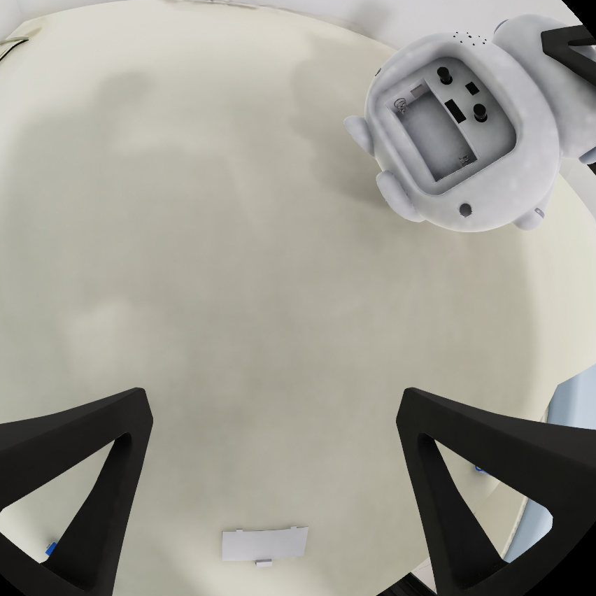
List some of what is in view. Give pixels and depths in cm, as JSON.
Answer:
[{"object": "rounded plastic gadget", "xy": [464, 136], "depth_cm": 12.0}, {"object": "grey battery cover", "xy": [294, 541], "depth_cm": 14.1}]

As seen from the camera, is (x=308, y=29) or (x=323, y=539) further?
(x=308, y=29)

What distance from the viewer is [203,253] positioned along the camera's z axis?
0.154 m

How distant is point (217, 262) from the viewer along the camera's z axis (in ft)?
0.512

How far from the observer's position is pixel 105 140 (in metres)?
0.141

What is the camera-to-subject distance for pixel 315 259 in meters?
0.175

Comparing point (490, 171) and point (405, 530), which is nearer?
point (490, 171)

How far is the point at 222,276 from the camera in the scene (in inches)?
6.12

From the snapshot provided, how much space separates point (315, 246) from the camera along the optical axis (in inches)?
6.95

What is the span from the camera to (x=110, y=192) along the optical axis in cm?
14.0

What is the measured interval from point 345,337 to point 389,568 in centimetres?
23.1

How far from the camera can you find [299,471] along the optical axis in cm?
15.2

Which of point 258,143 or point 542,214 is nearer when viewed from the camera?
point 542,214

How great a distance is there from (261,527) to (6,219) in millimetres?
277

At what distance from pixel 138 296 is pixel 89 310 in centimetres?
3.3

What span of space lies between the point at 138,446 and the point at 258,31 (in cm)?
36.3

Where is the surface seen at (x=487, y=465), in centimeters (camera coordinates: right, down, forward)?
(3.8, 3.3, 3.8)

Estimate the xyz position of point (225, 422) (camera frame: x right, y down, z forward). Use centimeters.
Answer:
(-4.0, 7.2, 14.4)
